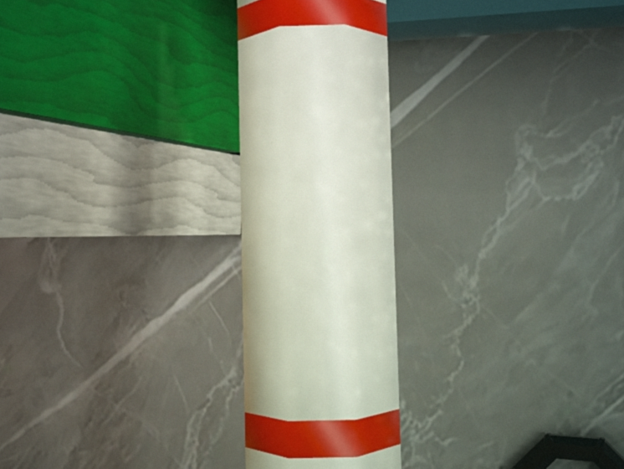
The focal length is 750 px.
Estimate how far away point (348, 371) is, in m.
0.083
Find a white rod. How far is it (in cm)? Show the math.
Position in the image: (299, 219)
Edges: (241, 202), (392, 199)
Size in the image = sqrt((392 - 241)^2 + (202 - 199)^2) = 151 px
Actual size ≈ 1.8 cm
Distance from the camera = focal length * actual size / size in the image = 750 * 1.8 / 151 = 8.9 cm
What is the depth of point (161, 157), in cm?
23.3
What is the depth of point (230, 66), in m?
0.268
